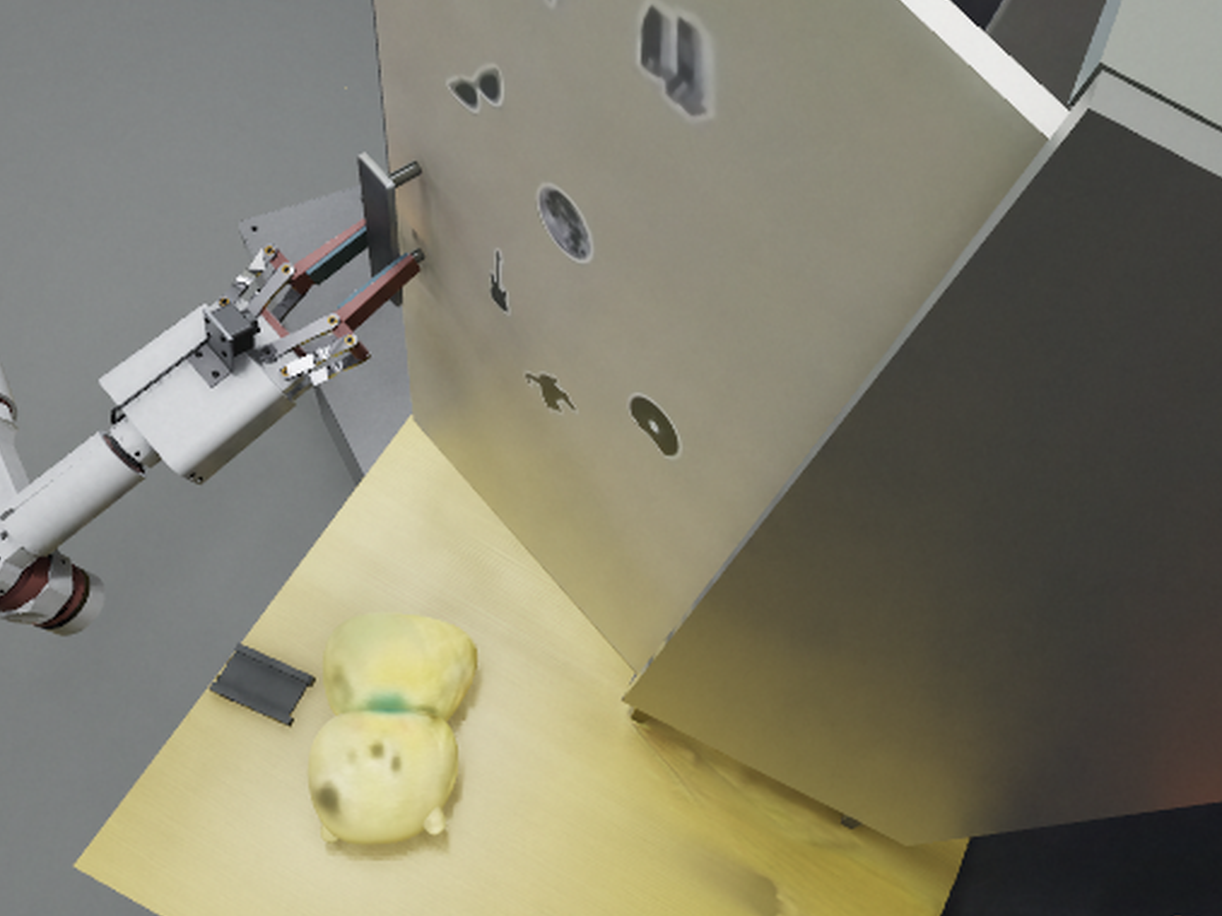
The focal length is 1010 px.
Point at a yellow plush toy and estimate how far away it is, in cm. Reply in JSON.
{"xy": [377, 707], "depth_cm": 97.6}
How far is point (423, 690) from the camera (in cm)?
98.9
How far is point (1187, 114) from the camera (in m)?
0.267
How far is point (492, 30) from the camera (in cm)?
49.0
